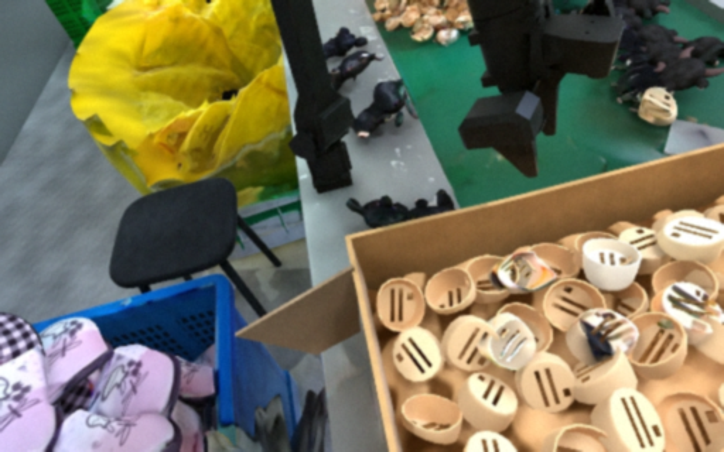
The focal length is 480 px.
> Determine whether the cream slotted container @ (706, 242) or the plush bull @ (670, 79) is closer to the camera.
the cream slotted container
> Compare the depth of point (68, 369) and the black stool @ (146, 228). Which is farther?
the black stool @ (146, 228)
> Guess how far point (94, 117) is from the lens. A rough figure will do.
129cm
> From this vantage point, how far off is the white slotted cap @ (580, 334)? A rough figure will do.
44cm
